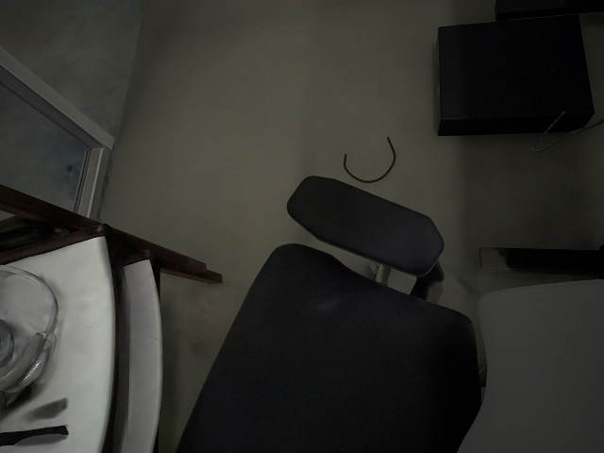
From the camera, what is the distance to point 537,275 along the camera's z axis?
110.2cm

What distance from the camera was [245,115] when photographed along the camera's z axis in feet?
4.87

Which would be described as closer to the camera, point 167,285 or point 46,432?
point 46,432

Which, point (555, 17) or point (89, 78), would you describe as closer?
point (555, 17)

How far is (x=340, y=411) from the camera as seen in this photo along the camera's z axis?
0.66m

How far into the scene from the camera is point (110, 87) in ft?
5.50

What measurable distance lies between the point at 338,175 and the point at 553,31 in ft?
2.56

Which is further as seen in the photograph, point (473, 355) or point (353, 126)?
point (353, 126)

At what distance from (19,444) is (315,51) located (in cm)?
142.4

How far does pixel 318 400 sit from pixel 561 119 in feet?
3.45

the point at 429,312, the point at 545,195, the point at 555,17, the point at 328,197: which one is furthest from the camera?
the point at 555,17

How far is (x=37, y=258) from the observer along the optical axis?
729 millimetres

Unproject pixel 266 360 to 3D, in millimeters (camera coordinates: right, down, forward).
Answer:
(-63, 237, 716)

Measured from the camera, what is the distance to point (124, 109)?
1.62 m

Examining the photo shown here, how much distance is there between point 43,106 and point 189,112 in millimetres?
471

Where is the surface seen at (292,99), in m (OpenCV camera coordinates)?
(-0.036, -0.461, 1.466)

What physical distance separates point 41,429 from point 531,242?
1.20 metres

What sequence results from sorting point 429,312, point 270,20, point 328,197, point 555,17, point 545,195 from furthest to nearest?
1. point 270,20
2. point 555,17
3. point 545,195
4. point 429,312
5. point 328,197

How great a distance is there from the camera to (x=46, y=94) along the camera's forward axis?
1.26 metres

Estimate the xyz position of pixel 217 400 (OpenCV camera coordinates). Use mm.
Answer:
(-151, 311, 720)

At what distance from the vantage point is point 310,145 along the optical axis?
1386mm

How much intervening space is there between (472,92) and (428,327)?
2.795ft

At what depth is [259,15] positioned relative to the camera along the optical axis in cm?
163.8
